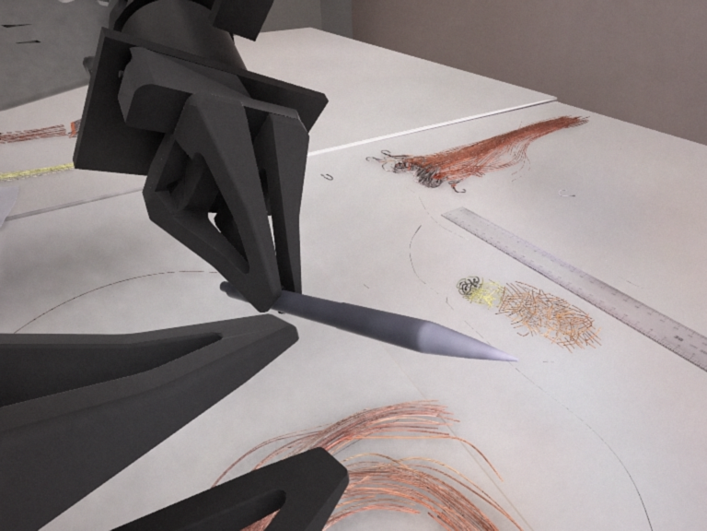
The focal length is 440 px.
[INFO] the yellow strands located at (14,173) observed depth: 61.4 cm.
[INFO] the clear plastic ruler located at (602,293) observed depth: 37.7 cm.
[INFO] the spot at pixel (427,121) observed depth: 75.7 cm.
[INFO] the spot at pixel (691,64) observed depth: 141.6 cm.
